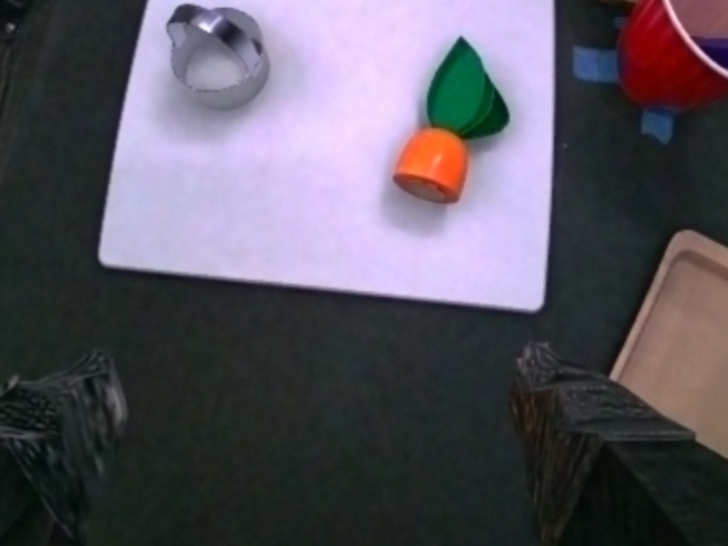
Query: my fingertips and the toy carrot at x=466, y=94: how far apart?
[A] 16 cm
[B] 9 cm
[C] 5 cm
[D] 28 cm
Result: D
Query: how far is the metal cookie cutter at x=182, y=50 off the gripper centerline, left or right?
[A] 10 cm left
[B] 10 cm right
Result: A
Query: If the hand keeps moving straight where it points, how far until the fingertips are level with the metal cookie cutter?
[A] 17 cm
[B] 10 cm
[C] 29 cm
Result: C
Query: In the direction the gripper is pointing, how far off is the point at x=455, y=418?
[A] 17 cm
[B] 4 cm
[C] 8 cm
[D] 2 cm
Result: A
